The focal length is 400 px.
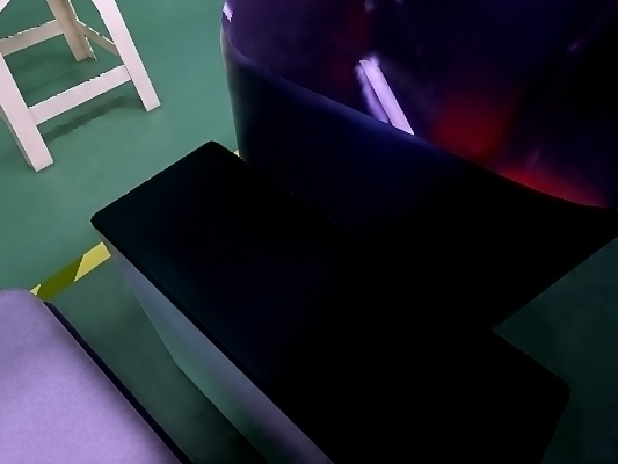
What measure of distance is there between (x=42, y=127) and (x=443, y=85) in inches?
39.70

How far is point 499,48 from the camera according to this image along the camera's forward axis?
56.7 centimetres

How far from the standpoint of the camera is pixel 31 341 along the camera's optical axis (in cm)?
49.9

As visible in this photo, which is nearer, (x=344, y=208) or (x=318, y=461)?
(x=318, y=461)

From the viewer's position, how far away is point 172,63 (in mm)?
1248

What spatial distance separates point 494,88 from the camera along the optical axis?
60.7cm

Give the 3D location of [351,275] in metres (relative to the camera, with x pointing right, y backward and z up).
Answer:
(0.037, -0.347, -0.038)

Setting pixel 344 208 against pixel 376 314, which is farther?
pixel 344 208

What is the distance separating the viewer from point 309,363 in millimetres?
299

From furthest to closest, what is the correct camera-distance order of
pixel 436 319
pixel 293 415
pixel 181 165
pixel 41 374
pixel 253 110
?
pixel 41 374 > pixel 181 165 > pixel 253 110 > pixel 436 319 > pixel 293 415

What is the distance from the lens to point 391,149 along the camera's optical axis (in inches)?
11.64

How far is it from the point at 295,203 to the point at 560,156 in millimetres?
311

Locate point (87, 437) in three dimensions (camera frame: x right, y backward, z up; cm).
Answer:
(-25.1, -43.9, -23.3)

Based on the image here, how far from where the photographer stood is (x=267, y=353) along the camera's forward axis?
0.301 metres

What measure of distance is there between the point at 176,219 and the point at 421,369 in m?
0.246

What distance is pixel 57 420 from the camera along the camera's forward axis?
44.7 centimetres

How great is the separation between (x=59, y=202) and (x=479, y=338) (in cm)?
91.8

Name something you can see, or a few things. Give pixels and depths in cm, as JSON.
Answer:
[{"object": "stool", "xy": [19, 121], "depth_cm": 85.5}]
